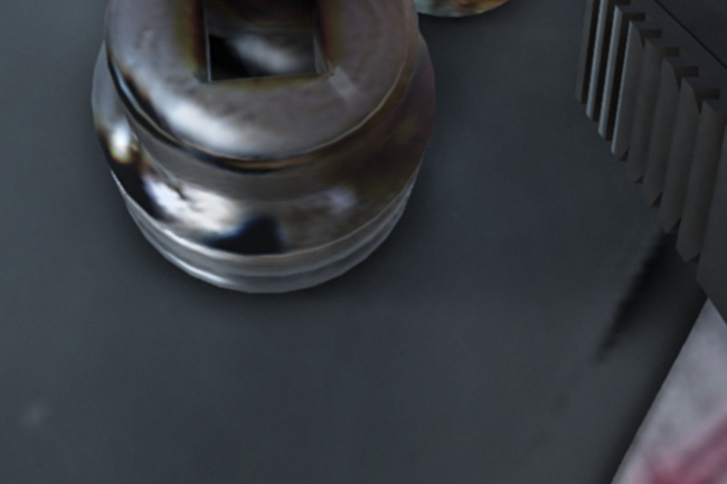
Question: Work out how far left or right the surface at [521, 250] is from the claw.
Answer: Right 3.5 cm

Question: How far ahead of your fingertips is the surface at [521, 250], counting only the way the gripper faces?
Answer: 2.9 cm

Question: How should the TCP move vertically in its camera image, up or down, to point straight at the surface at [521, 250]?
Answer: Down

